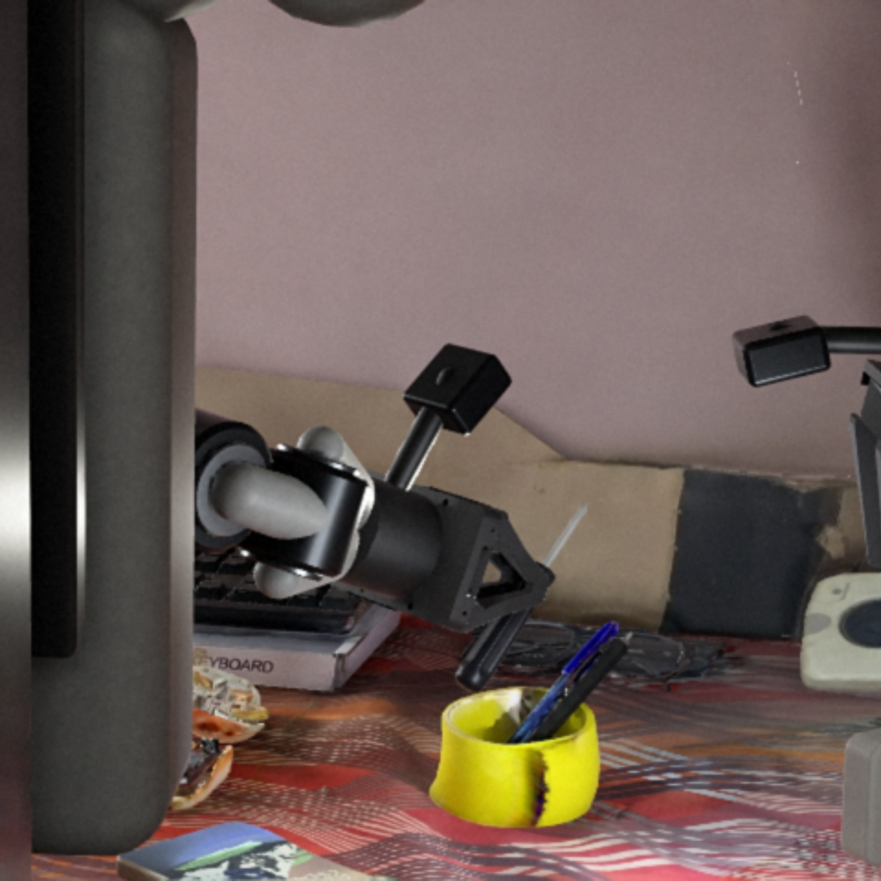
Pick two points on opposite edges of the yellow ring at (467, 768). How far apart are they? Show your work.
Physical size ≈ 8.7 cm
Opposite edges: (440, 757), (600, 757)
Apparent size = 600 − 440 = 160 px
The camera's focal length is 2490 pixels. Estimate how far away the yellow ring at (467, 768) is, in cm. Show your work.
Distance = focal length × physical size ÷ apparent size = 2490 × 8.7 ÷ 160 = 135.4 cm
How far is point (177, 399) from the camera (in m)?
0.831
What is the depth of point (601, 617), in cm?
171.6
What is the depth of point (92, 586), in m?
0.813
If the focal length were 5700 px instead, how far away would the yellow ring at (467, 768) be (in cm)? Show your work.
Distance = focal length × physical size ÷ apparent size = 5700 × 8.7 ÷ 160 = 309.9 cm
